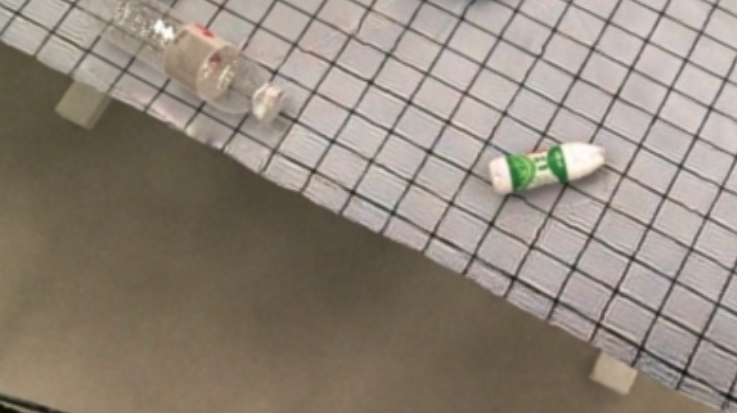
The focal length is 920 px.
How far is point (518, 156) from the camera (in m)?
0.924
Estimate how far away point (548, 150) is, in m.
0.927
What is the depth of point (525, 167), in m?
0.915
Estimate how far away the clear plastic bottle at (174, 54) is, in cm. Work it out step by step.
True size: about 6.1 cm
Endpoints: (163, 73), (194, 22)
Size in the image = sqrt((194 - 163)^2 + (73 - 22)^2) = 60 px
Depth = focal length * true size / size in the image = 920 * 6.1 / 60 = 93.5 cm
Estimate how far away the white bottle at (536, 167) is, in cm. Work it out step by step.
True size: about 11.8 cm
Endpoints: (491, 178), (603, 153)
Size in the image = sqrt((603 - 491)^2 + (178 - 153)^2) = 115 px
Depth = focal length * true size / size in the image = 920 * 11.8 / 115 = 94.4 cm
